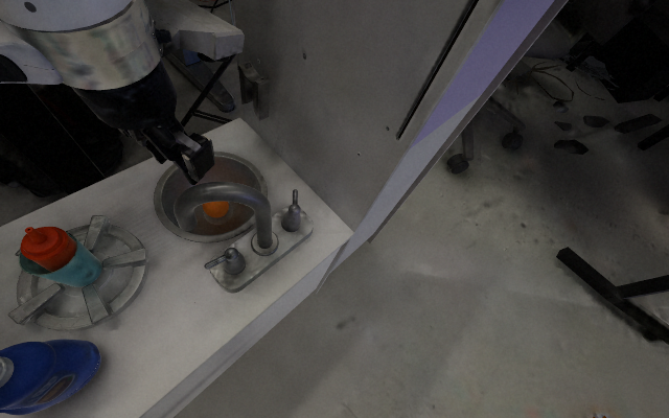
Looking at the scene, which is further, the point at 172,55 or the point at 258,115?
the point at 172,55

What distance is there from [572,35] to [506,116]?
0.338 m

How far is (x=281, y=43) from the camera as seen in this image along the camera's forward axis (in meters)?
0.343

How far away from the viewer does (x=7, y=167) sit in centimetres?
78.0

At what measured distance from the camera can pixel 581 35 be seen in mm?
990

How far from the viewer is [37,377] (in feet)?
0.796

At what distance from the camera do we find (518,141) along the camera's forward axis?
131.2 cm

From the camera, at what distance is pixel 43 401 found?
0.874 ft

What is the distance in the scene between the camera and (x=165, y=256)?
15.59 inches

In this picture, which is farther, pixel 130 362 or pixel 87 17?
pixel 130 362

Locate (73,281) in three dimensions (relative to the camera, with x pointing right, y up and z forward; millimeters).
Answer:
(-291, -81, 326)

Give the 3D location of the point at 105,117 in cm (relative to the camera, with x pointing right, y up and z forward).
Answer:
(-20.4, 8.2, 26.0)

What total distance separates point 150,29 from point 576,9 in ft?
4.314

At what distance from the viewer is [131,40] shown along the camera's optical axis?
0.687 feet

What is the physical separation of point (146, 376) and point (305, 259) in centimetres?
22.9

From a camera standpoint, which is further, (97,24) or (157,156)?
(157,156)

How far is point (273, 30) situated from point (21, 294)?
418 millimetres
